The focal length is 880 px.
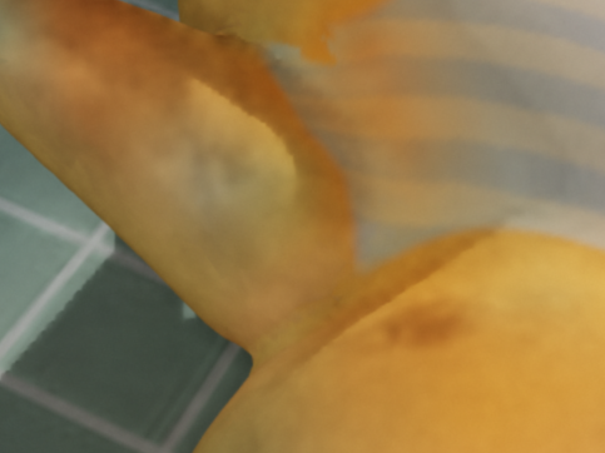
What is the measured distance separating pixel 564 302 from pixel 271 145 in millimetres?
43

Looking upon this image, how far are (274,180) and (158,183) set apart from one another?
1.6 cm

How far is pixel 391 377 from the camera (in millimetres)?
97

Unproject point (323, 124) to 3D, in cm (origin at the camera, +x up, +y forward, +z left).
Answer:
(1.4, 11.9, -0.3)

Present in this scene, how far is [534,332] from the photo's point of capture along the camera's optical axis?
0.10m

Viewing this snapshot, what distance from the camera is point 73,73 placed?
120 millimetres

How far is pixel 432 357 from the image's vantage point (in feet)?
0.32

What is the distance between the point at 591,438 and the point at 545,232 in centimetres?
3.0

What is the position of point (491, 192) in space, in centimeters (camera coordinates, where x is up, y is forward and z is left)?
(0.4, 11.1, -2.4)

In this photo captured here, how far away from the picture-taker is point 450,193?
112 millimetres

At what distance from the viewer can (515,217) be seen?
110 millimetres

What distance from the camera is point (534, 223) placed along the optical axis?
0.11m

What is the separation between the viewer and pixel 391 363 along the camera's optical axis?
9.9cm

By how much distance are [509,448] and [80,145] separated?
0.227 ft

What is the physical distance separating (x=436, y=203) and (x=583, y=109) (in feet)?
0.07

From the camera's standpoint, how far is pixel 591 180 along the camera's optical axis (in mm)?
110

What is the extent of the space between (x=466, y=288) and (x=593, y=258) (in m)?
0.02

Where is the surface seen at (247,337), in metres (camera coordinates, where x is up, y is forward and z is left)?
(-0.015, 0.122, 0.007)
